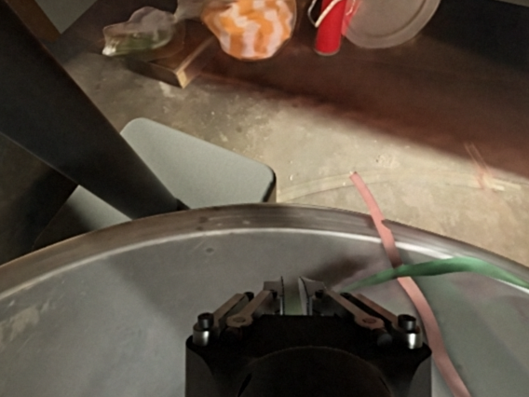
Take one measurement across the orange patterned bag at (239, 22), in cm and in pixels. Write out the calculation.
Physical size ~ 46.1 cm
Endpoints: (202, 22), (295, 22)
Size in pixels = 295 - 202 = 93 px
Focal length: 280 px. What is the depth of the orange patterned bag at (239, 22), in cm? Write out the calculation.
Distance from the camera = focal length * physical size / size in pixels = 280 * 46.1 / 93 = 138.8 cm
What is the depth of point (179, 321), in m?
0.250
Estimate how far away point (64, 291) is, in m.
0.264
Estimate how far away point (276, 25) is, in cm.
137.9
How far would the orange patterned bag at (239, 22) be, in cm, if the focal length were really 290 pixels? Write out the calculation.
Distance from the camera = focal length * physical size / size in pixels = 290 * 46.1 / 93 = 143.8 cm
